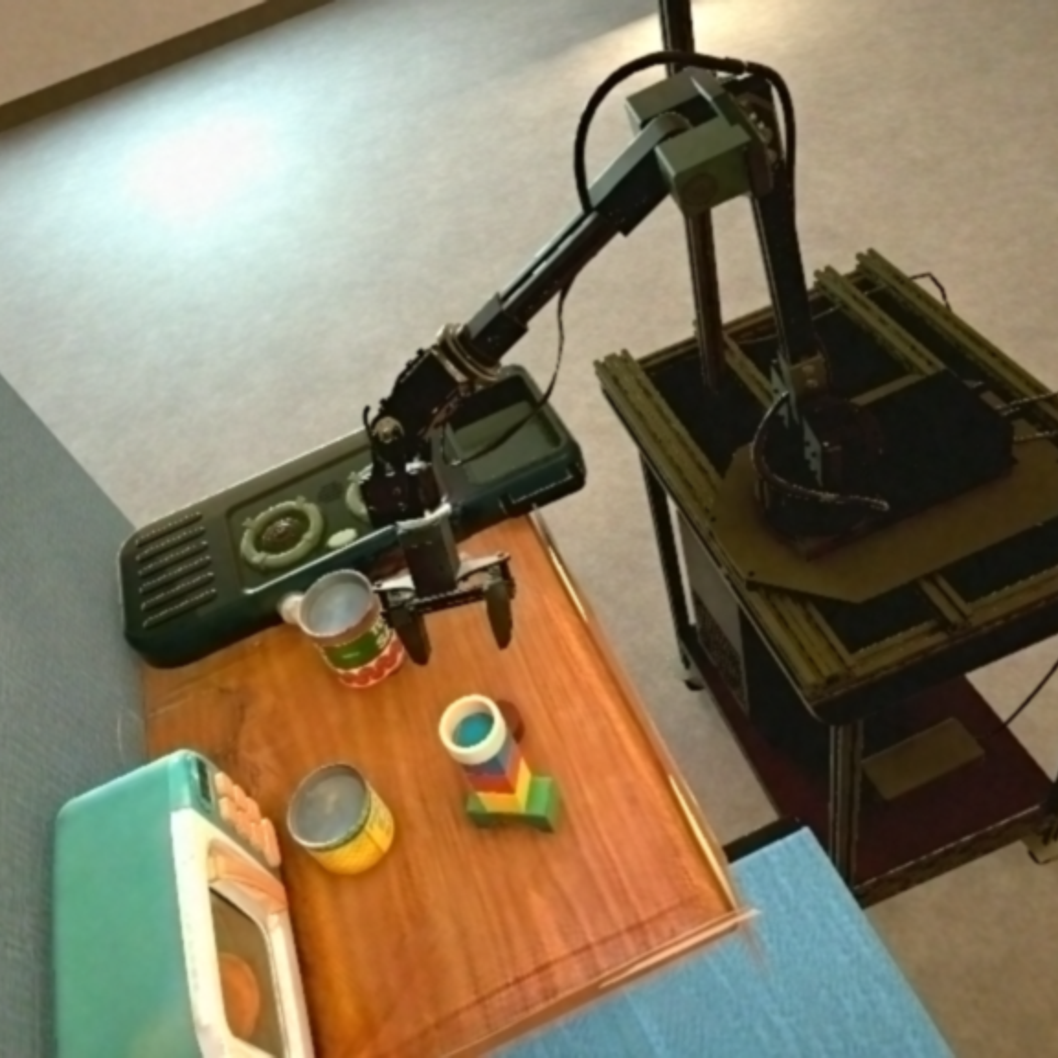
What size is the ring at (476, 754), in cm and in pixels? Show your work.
True span ≈ 4.5 cm
Opposite edges: (457, 699), (488, 760)
Span in pixels = √((488 - 457)² + (760 - 699)²) = 68 px
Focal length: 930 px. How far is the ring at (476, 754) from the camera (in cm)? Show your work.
Distance = focal length · true span / span in pixels = 930 · 4.5 / 68 = 61.5 cm
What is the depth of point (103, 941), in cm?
55.1
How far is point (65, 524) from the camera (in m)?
0.878
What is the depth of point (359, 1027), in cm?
63.2
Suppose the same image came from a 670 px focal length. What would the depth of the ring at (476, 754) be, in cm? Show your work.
Distance = focal length · true span / span in pixels = 670 · 4.5 / 68 = 44.3 cm
